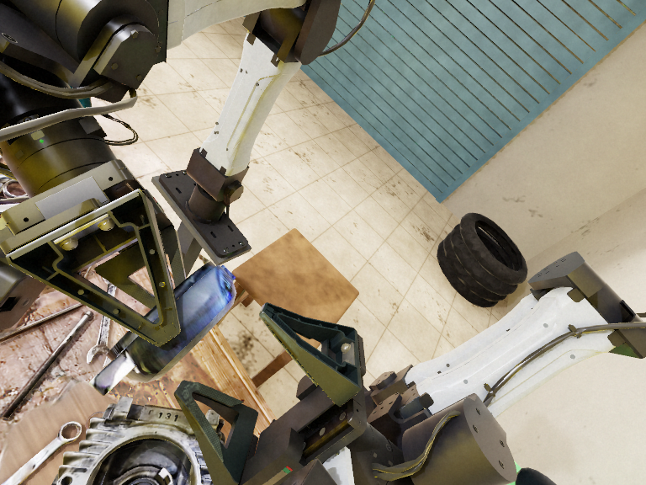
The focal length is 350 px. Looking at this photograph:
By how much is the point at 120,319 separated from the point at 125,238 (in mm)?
44

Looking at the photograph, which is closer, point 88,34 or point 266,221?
point 88,34

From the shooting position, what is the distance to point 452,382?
336 millimetres

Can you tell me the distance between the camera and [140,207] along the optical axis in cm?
19.8

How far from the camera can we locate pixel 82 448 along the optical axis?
0.302 m

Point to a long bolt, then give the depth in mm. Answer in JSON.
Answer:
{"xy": [57, 352], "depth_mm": 419}

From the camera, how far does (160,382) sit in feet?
1.525

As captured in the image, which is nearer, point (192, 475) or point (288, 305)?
point (192, 475)

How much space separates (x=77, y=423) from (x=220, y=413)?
8.57 inches

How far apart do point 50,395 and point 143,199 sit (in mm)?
363

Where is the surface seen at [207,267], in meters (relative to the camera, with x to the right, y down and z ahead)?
(-0.077, 0.016, 0.232)

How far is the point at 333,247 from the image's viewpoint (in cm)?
199.2

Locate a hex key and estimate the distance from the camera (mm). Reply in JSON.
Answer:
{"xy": [13, 335], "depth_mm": 409}

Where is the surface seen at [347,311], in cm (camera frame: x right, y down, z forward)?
(12.4, 34.7, 175.3)

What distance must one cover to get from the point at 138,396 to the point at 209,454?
24.3 centimetres

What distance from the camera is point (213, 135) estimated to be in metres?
0.509

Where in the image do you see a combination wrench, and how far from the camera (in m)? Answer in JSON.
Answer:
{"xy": [15, 478], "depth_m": 0.344}

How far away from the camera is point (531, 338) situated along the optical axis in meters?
0.329

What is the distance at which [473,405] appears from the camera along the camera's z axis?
269mm

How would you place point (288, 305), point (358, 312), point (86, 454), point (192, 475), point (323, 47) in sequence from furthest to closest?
1. point (358, 312)
2. point (288, 305)
3. point (323, 47)
4. point (192, 475)
5. point (86, 454)
